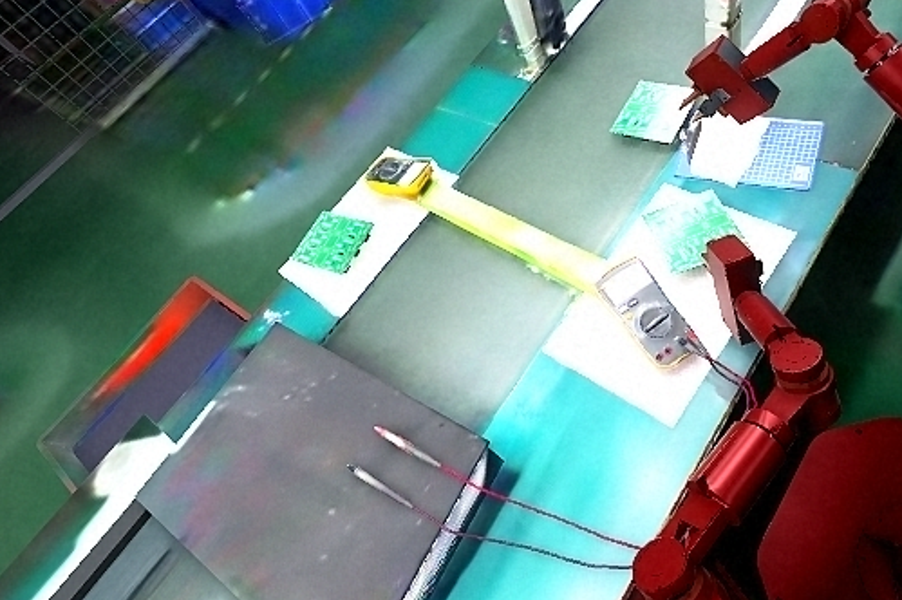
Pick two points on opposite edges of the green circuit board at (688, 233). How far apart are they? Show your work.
Physical size ≈ 13.2 cm
Opposite edges: (657, 245), (731, 217)
Size in pixels = √((731 − 657)² + (245 − 217)²) = 79 px
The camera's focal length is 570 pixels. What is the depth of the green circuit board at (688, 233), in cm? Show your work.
Distance = focal length × physical size ÷ size in pixels = 570 × 13.2 ÷ 79 = 95.2 cm
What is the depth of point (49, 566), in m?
1.01
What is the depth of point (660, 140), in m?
1.10
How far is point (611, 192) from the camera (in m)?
1.11
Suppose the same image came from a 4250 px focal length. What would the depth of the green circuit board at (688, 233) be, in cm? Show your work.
Distance = focal length × physical size ÷ size in pixels = 4250 × 13.2 ÷ 79 = 710.1 cm
